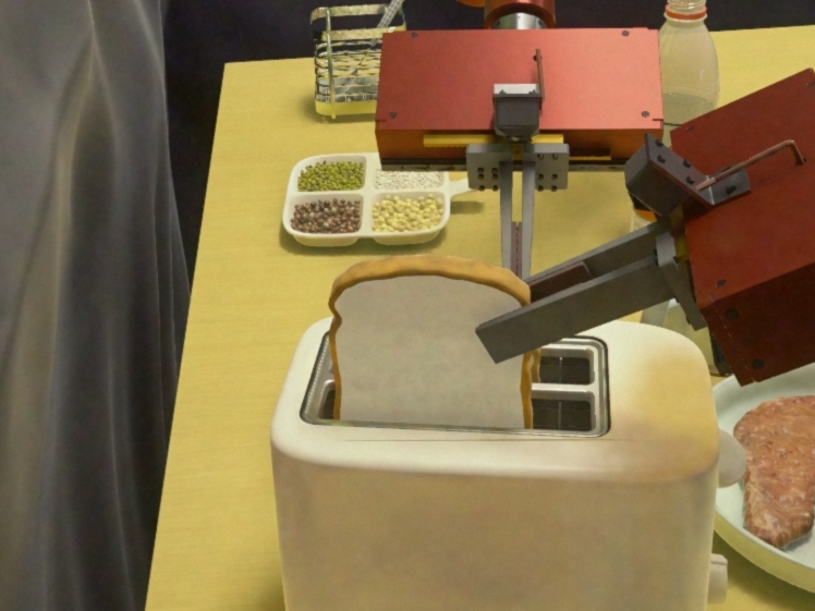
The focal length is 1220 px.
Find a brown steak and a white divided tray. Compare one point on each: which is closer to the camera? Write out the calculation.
Brown steak: at (779, 467), depth ≈ 76.5 cm
White divided tray: at (365, 219), depth ≈ 106.8 cm
Comparison: 76.5 < 106.8
Answer: brown steak
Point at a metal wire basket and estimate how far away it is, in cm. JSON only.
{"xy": [364, 99], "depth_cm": 131.1}
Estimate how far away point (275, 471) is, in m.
0.595
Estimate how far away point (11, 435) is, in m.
0.646
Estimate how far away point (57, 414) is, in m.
0.983
